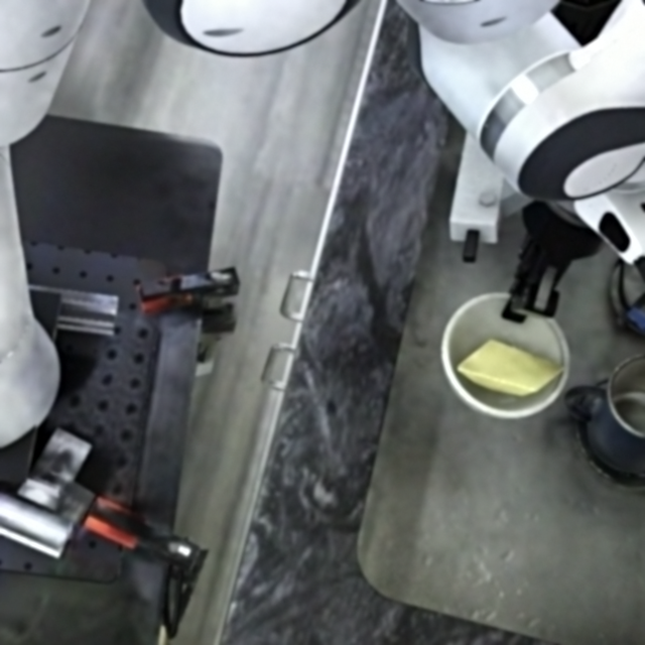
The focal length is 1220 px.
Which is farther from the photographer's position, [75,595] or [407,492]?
[407,492]

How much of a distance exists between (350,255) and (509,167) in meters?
0.298

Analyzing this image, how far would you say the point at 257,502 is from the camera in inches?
39.20

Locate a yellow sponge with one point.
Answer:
(499, 367)

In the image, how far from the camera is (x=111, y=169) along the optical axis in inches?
47.21

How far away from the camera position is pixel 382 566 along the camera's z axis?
1.136 metres

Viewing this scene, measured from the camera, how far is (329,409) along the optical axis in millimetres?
1038

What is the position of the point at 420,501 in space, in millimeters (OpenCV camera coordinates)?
(94, 172, 1169)

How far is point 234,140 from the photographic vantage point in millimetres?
2066

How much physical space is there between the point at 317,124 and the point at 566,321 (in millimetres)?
935

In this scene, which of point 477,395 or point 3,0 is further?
point 477,395

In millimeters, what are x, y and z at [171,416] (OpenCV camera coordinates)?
(-137, 86, 1109)

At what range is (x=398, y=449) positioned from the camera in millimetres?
1185

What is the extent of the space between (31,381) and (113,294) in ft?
0.558

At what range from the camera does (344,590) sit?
978 mm

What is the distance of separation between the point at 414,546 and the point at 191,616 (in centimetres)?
68.1

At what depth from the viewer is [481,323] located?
1110mm

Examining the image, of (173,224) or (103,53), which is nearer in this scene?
(173,224)
